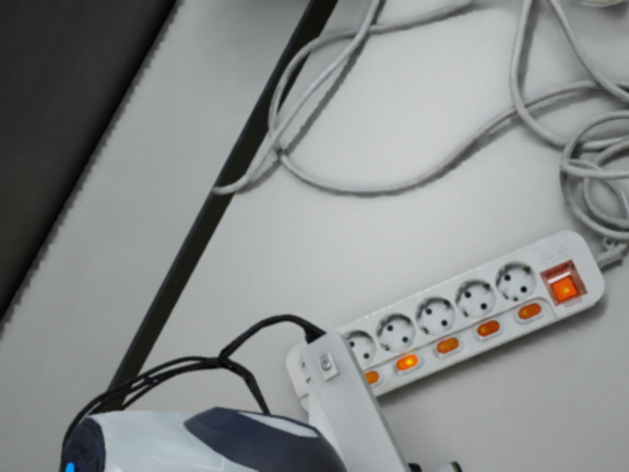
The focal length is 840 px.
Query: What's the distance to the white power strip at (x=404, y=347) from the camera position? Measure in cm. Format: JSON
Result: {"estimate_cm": 83.0}
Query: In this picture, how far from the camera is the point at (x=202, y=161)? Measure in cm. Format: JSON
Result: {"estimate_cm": 93.1}
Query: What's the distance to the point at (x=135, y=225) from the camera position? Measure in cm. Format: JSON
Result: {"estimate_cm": 93.3}
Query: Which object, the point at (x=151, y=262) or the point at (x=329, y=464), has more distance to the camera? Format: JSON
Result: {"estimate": "point at (x=151, y=262)"}
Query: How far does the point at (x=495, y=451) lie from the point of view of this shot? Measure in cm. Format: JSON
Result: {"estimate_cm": 81.7}
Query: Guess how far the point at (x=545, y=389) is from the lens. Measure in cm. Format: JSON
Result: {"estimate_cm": 81.7}
